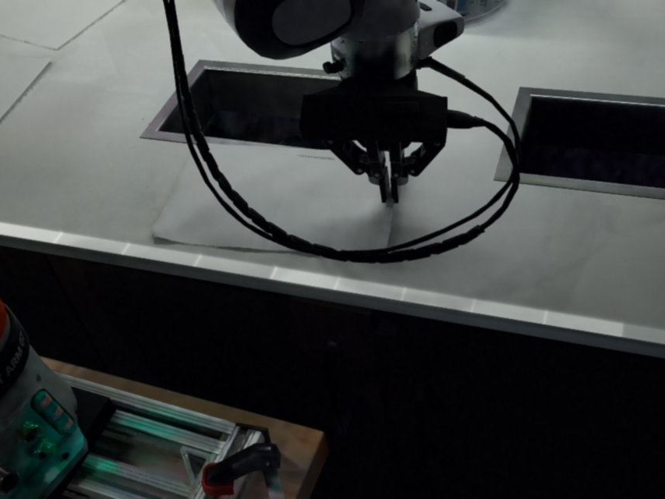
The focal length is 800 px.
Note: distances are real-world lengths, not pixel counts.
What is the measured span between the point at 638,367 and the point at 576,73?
1.434ft

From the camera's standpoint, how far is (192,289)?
0.939m

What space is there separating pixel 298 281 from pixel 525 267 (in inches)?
9.34

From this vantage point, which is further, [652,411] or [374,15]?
[652,411]

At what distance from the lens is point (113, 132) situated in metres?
1.092

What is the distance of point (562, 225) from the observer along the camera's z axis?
0.866m

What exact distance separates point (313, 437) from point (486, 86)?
516mm

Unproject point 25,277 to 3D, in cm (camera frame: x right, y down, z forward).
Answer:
(-39.9, 3.7, 104.9)

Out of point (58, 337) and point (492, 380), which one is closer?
point (492, 380)

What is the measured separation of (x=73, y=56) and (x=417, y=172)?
2.180ft

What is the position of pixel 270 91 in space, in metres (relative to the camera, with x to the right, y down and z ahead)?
(-0.090, -0.230, 1.171)

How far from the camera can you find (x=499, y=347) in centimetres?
83.9

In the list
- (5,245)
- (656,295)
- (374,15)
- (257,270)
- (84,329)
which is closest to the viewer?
(374,15)

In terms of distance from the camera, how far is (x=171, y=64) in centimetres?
119.6

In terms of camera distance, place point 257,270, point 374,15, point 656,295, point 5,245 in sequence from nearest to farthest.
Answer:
point 374,15 → point 656,295 → point 257,270 → point 5,245

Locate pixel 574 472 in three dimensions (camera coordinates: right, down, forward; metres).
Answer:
(0.292, 0.269, 0.966)

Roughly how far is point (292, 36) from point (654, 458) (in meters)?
0.612

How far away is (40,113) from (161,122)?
19.3 cm

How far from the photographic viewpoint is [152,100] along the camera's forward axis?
1.134 m

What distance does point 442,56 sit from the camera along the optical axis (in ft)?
3.682

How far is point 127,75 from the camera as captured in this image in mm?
1189

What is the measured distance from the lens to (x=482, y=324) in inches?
32.13

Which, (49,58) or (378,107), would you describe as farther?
(49,58)
